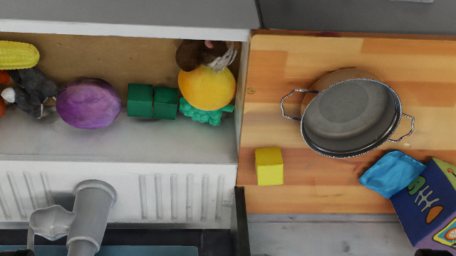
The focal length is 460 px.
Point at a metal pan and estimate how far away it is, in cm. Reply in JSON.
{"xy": [337, 104], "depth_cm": 47.0}
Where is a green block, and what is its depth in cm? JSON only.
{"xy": [161, 104], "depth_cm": 55.2}
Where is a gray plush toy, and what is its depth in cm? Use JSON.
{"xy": [33, 97], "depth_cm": 52.5}
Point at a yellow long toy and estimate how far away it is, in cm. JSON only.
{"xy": [15, 54], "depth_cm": 48.6}
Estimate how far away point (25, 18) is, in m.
0.415
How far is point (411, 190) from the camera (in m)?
0.526
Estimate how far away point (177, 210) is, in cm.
56.4
